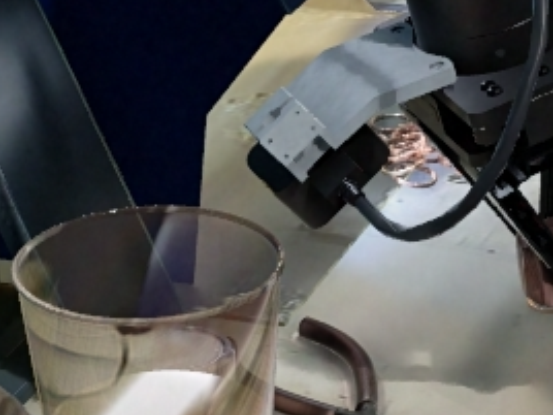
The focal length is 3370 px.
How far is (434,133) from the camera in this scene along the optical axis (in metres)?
1.265

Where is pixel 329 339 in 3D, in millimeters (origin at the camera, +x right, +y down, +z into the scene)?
(21, 53, 1360)

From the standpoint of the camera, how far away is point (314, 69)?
1.244 metres

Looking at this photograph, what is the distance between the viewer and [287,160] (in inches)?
47.03

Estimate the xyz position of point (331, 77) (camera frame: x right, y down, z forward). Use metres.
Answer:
(0.020, -0.048, 1.232)

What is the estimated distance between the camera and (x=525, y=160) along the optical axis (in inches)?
47.72

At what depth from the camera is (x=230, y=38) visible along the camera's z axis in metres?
1.371

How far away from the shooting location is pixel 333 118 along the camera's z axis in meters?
1.212

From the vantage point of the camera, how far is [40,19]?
1344 mm

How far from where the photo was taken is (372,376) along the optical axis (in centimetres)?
132.4

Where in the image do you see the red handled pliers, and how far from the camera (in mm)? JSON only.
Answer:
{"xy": [341, 343], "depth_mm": 1353}

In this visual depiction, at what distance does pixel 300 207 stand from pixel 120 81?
0.196 m
